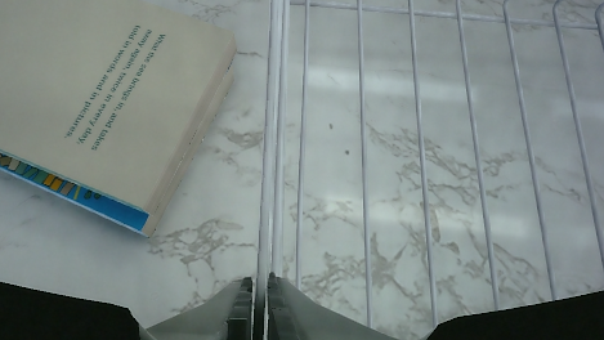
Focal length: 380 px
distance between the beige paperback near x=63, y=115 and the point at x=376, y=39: 23.8 cm
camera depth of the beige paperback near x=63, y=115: 21.5 cm
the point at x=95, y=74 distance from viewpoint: 22.6 cm
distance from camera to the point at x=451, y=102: 30.3 cm
